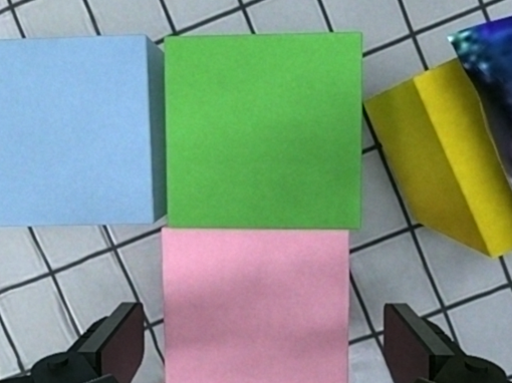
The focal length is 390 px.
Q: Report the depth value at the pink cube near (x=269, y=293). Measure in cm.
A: 14.3
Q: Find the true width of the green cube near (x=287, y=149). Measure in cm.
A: 7.0
